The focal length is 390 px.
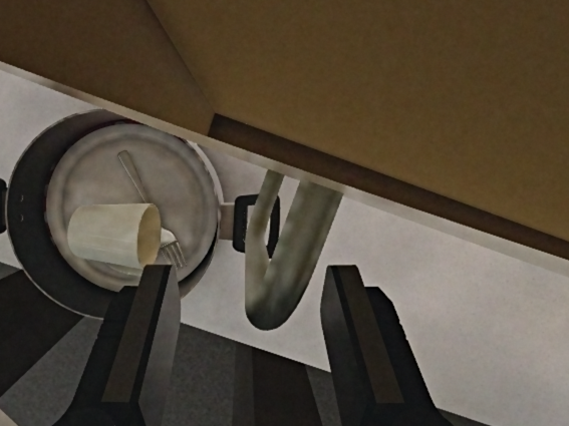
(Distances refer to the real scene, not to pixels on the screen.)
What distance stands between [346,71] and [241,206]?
0.387m

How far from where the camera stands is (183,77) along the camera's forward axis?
107 millimetres

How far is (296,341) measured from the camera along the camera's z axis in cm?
57.6

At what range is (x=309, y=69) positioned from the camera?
0.232 ft

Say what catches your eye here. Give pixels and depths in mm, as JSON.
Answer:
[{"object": "black pot", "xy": [29, 222], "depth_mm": 455}, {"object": "dish", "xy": [46, 186], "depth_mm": 484}, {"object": "fork", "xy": [124, 155], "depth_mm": 480}, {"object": "mug", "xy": [125, 235], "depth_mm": 418}]

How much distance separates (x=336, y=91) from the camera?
0.080 m

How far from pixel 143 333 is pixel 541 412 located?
740 mm

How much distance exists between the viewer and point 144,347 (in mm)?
76

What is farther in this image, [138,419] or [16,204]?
[16,204]

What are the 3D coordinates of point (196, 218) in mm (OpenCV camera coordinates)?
(-117, 7, 505)

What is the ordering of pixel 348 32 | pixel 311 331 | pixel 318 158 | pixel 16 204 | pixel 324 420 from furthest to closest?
pixel 324 420
pixel 311 331
pixel 16 204
pixel 318 158
pixel 348 32

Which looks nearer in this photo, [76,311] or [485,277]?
[76,311]

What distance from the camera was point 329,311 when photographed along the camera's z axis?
100 millimetres

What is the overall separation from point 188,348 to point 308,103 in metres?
1.503

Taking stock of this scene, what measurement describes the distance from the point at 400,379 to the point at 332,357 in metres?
0.021

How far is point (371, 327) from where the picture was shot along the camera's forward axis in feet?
0.276

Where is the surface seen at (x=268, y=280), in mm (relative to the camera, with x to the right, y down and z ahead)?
(-3, 11, 67)

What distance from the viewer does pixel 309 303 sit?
0.570m
